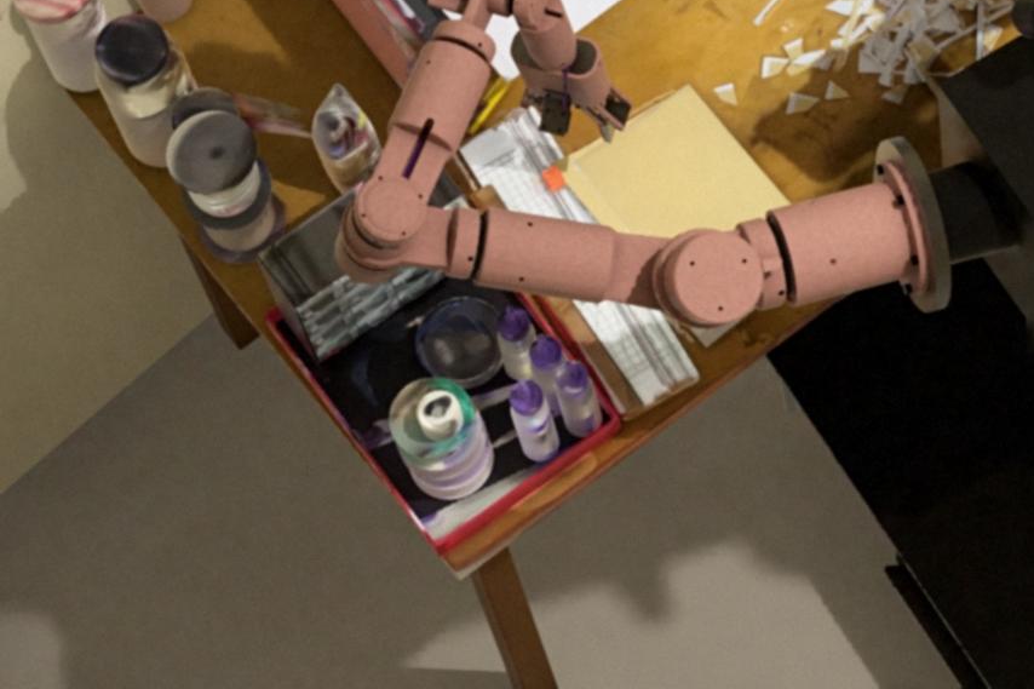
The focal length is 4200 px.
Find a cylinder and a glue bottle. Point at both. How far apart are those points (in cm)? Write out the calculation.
Cylinder: at (220, 181), depth ≈ 423.0 cm
Glue bottle: at (529, 430), depth ≈ 418.0 cm
Difference across the image ≈ 39.8 cm
Depth difference = 423.0 - 418.0 = 5.0 cm
Straight-line distance = sqrt(difference across the image^2 + depth difference^2) = sqrt(39.8^2 + 5.0^2) = 40.1 cm
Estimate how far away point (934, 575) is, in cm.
462.2
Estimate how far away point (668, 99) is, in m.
4.431
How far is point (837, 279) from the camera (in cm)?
390.5
